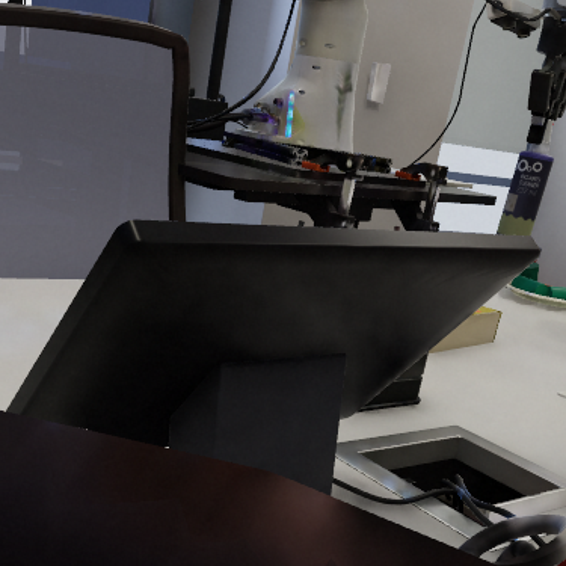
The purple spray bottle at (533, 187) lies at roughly one hundred thirty centimetres from the camera.
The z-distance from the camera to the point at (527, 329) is one hundred nineteen centimetres.
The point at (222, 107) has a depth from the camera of one hundred ninety-four centimetres.
